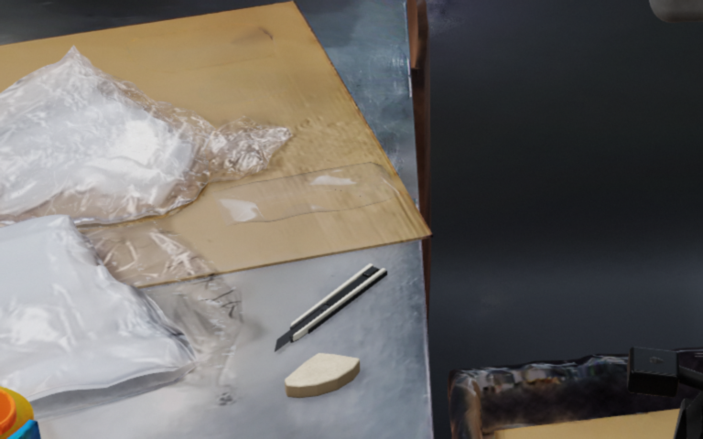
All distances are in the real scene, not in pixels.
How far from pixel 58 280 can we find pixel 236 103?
41.9cm

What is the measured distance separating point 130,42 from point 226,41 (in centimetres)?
10.6

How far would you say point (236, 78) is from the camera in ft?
9.803

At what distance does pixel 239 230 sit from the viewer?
2711mm

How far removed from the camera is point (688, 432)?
2.362 metres

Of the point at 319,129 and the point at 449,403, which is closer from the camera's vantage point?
the point at 449,403

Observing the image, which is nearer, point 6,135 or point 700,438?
point 700,438

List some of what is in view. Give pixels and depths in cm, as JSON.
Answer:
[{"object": "clear plastic bag", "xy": [335, 190], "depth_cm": 272.4}, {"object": "beige block", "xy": [329, 369], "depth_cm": 247.7}, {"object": "trimming knife", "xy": [303, 323], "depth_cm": 256.0}]

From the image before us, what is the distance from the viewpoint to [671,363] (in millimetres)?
2344

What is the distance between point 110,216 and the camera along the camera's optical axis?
2.725 meters

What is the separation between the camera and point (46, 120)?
279.3cm

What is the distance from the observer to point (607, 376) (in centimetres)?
261.6

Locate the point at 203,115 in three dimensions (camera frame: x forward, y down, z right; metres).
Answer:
(2.918, -0.109, -0.155)

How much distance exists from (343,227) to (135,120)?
0.269 meters

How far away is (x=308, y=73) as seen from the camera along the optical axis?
117.75 inches

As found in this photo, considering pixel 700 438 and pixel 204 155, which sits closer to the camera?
pixel 700 438

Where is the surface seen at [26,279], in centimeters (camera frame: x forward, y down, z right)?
(259.6, 5.6, -30.3)

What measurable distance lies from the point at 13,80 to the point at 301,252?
49.3 centimetres
